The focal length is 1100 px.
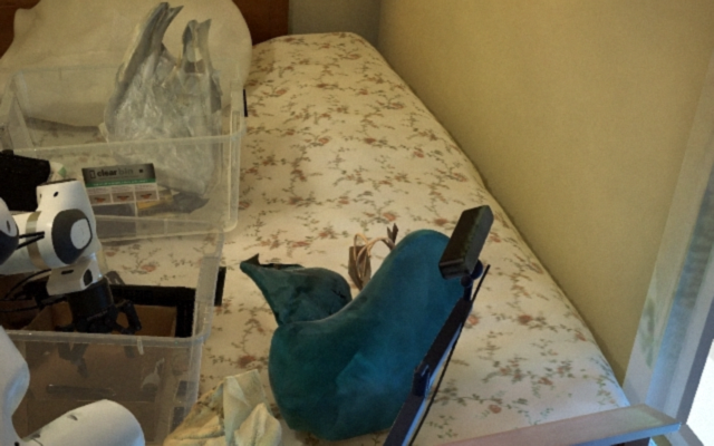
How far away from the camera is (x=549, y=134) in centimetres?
259.1

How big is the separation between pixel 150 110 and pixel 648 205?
3.717ft

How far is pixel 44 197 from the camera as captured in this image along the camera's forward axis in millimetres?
1810

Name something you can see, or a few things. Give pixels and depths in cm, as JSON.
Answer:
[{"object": "grey plastic bag", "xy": [187, 80], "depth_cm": 249.3}]

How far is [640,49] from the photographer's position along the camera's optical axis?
2.196m

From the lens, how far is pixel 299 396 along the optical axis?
188.6 centimetres

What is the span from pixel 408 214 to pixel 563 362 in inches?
22.42

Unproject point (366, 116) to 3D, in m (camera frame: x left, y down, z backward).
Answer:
(-0.025, -0.284, -2.934)

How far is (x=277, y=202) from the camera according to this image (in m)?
2.630

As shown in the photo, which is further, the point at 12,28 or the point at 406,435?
the point at 12,28

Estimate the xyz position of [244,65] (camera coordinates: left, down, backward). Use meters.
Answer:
(0.310, -0.437, -3.046)

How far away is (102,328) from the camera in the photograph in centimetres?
192.4

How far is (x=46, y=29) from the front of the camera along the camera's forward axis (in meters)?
2.967

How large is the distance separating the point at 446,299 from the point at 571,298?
74.7cm

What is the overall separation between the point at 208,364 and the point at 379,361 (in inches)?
16.08

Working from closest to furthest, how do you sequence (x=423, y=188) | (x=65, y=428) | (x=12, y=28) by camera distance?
(x=65, y=428), (x=423, y=188), (x=12, y=28)

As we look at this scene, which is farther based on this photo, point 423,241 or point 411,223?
point 411,223

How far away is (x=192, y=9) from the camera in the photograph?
3.027 meters
